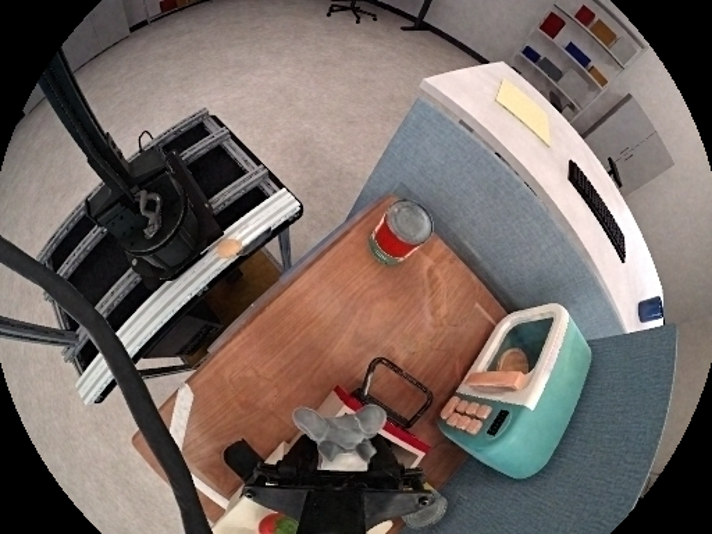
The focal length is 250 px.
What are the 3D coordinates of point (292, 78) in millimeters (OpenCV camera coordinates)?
(-436, -1298, 1376)

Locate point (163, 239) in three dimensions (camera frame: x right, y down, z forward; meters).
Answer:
(-0.202, -0.028, 0.212)

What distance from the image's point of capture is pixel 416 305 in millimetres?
358

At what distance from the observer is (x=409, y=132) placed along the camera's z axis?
353mm

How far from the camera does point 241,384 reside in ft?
0.90

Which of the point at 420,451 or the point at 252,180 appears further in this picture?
the point at 252,180

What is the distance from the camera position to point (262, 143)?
1156 mm

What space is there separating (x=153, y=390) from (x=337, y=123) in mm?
1624

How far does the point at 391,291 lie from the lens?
1.168 ft

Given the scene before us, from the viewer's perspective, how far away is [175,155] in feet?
1.04

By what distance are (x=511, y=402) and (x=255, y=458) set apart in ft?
1.04

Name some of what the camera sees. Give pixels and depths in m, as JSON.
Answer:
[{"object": "gray plush toy", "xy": [338, 437], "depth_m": 0.134}, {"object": "computer keyboard", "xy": [602, 214], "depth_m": 0.491}, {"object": "tall can", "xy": [391, 244], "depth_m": 0.310}]

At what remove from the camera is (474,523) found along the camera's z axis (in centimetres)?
17.8

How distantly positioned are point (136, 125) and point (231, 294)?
4.766 ft

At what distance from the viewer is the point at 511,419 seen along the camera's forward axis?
196mm

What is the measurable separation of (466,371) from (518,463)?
0.570 feet
